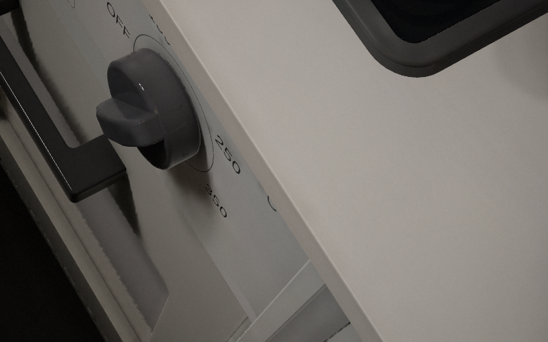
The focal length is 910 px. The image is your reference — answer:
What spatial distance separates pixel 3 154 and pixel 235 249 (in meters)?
0.436

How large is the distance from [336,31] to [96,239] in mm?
386

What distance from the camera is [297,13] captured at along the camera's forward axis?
0.824 feet

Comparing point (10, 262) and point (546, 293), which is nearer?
point (546, 293)

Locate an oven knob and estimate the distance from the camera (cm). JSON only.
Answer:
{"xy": [155, 122], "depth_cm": 28.3}

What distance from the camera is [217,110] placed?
0.801 ft

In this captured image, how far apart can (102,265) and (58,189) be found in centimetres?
6.1

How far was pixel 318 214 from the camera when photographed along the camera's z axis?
0.756ft

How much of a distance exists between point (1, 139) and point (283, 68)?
485 mm

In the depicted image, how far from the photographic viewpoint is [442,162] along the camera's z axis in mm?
244

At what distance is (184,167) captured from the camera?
327 millimetres

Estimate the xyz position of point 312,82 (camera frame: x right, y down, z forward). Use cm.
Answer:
(1.0, -2.4, 24.4)

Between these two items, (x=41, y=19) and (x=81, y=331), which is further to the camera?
(x=81, y=331)

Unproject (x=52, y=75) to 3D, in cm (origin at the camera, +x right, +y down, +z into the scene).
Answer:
(-10.7, -4.6, 44.1)

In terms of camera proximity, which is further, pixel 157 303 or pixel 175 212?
pixel 157 303

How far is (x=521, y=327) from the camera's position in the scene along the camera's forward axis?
0.231 m

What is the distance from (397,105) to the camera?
0.247 m

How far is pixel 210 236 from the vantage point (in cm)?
33.9
